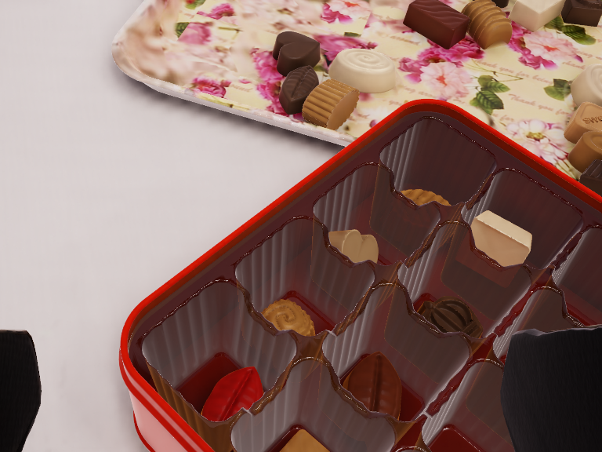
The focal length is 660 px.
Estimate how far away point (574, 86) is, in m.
0.396
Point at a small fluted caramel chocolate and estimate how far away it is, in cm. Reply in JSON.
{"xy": [320, 107], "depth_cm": 34.4}
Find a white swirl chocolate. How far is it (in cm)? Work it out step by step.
Location: (365, 64)
Edges: (328, 71), (395, 71)
Apparent size = 395 − 328 = 67 px
Real size ≈ 3.8 cm
Depth = focal length × real size / apparent size = 660 × 3.8 / 67 = 37.4 cm
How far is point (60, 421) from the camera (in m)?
0.252
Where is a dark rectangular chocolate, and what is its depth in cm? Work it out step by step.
Location: (422, 16)
Edges: (408, 5), (464, 37)
Apparent size = √((464 − 408)² + (37 − 5)²) = 64 px
Real size ≈ 4.1 cm
Depth = focal length × real size / apparent size = 660 × 4.1 / 64 = 42.3 cm
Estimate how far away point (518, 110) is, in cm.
38.3
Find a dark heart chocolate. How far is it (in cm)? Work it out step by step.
Location: (287, 48)
Edges: (273, 57), (319, 43)
Apparent size = √((319 − 273)² + (57 − 43)²) = 48 px
Real size ≈ 2.8 cm
Depth = focal length × real size / apparent size = 660 × 2.8 / 48 = 38.5 cm
